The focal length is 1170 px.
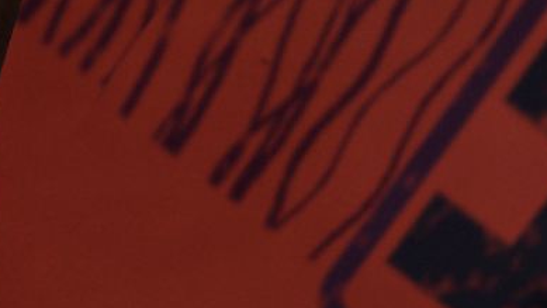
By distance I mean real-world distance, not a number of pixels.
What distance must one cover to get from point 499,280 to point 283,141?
3.0 cm

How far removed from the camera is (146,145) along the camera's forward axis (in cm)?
12.7

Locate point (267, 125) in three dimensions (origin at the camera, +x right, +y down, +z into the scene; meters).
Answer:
(-0.001, -0.003, 0.128)

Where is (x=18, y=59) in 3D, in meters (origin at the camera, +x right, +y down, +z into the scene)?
(-0.027, -0.010, 0.124)

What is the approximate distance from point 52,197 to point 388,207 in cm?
3.7

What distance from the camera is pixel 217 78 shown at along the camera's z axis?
4.95 inches

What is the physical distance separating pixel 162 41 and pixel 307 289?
33 millimetres

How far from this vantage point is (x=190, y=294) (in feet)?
0.43

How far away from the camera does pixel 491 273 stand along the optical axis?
134 millimetres

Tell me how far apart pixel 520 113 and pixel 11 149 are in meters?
0.06

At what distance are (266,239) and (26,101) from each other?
0.099 ft

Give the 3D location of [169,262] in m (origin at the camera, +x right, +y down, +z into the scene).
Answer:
(-0.012, 0.012, 0.131)

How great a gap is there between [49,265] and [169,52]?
0.03 m

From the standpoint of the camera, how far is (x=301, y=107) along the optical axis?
0.13 meters

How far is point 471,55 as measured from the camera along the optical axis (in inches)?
5.00

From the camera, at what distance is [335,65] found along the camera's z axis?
0.414 feet

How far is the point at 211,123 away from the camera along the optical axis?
127 millimetres

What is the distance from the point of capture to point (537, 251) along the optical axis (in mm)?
134
